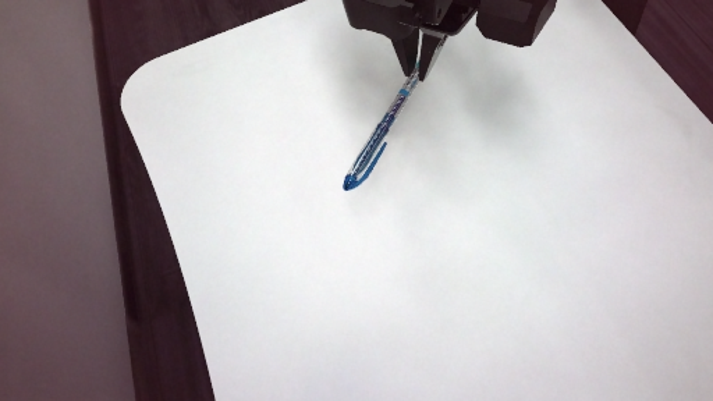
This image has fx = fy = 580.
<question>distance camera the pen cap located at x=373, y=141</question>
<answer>Somewhere near 45.7 centimetres.</answer>
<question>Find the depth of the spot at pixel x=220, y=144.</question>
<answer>Roughly 53.1 centimetres from the viewpoint.</answer>
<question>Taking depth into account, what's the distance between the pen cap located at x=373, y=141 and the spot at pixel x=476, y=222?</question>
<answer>Roughly 10.3 centimetres in a straight line.</answer>
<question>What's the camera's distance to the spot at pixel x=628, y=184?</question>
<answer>Estimated at 45.1 centimetres.</answer>
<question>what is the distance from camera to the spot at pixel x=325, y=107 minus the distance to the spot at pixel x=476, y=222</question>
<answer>Something like 7.9 centimetres.</answer>
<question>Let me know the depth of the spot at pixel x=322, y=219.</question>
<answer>Depth: 47.7 centimetres.</answer>
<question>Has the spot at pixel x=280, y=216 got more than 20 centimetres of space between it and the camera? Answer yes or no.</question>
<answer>Yes.</answer>
